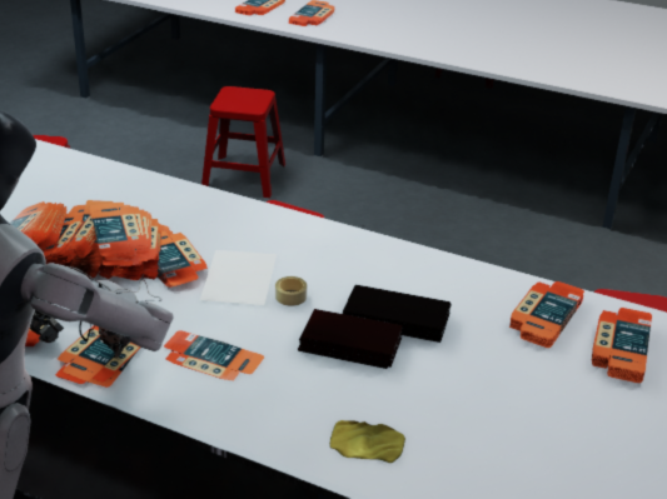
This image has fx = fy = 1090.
How long is the crumpled yellow scrap @ (x=359, y=442), measured along its longest visible side?
a) 0.2 metres
b) 0.3 metres
a
Please report the distance between the lens and the crumpled yellow scrap @ (x=359, y=442).
a) 2.9 metres
b) 5.4 metres
a
